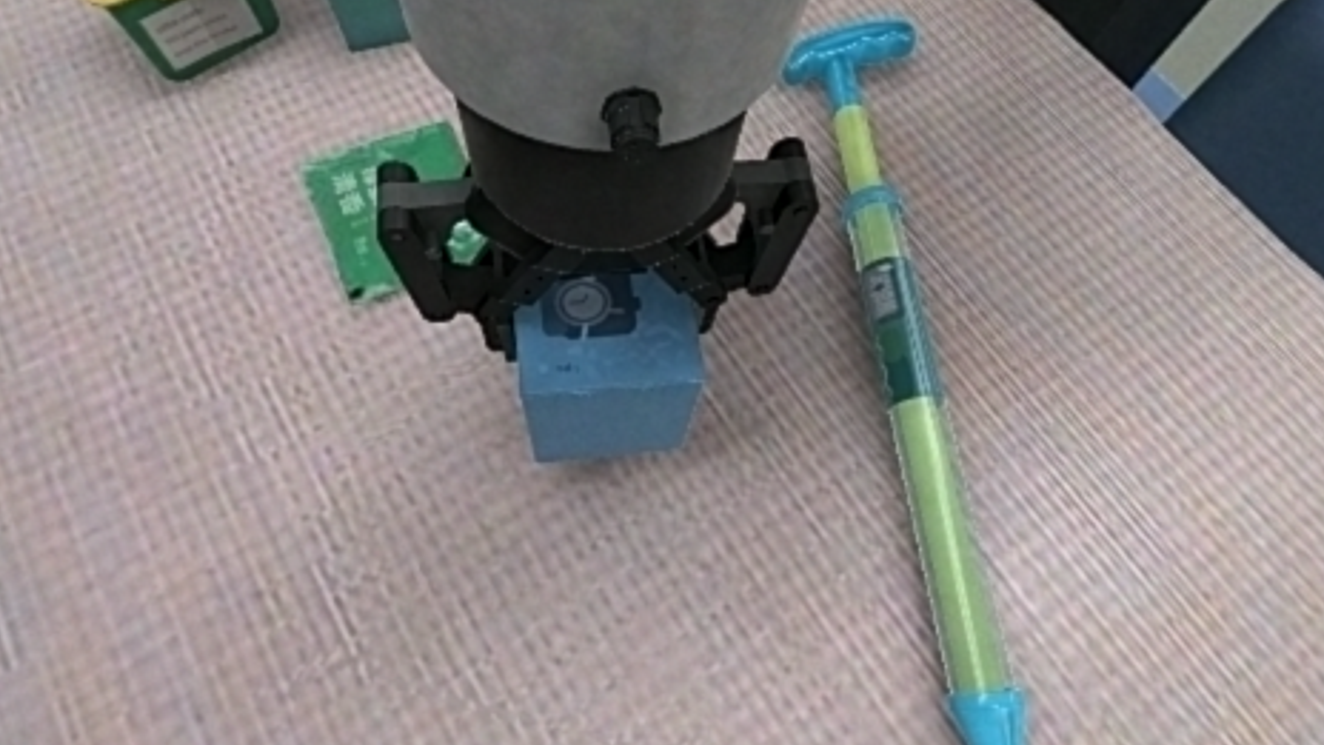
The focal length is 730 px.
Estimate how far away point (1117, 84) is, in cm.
46.6
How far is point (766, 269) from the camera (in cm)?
26.3
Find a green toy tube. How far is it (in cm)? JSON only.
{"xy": [905, 335], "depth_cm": 36.5}
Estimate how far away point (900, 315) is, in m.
0.369
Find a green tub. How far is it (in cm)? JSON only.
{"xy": [181, 12], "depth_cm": 40.6}
